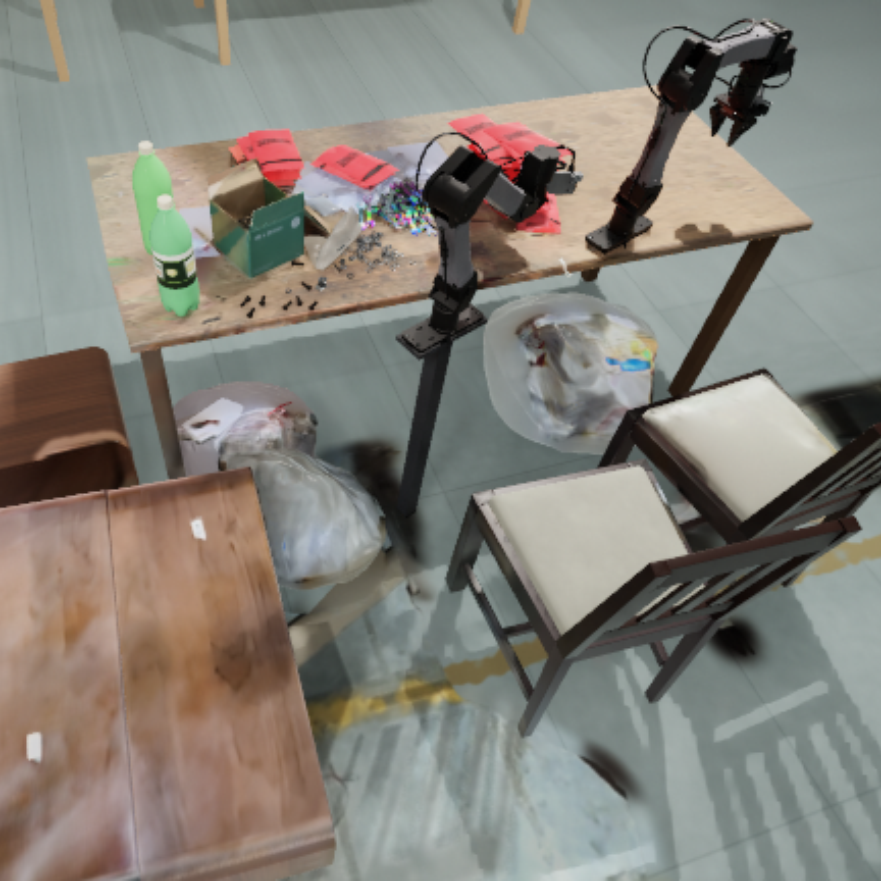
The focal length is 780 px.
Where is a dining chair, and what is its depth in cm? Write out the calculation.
Location: (610, 565)
Edge pixels: (628, 461), (684, 670)
Apparent size = √((684 - 628)² + (670 - 461)²) = 216 px
Real size ≈ 51.2 cm
Distance from the camera = focal length × real size / apparent size = 780 × 51.2 / 216 = 184.9 cm
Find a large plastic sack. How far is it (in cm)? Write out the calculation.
Location: (580, 396)
Edge pixels: (485, 367), (652, 378)
Apparent size = √((652 - 485)² + (378 - 367)²) = 167 px
Real size ≈ 52.0 cm
Distance from the camera = focal length × real size / apparent size = 780 × 52.0 / 167 = 242.9 cm
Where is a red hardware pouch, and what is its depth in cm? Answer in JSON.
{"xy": [345, 158], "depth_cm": 214.7}
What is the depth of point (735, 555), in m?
1.265
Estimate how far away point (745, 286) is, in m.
2.307
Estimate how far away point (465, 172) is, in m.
1.465
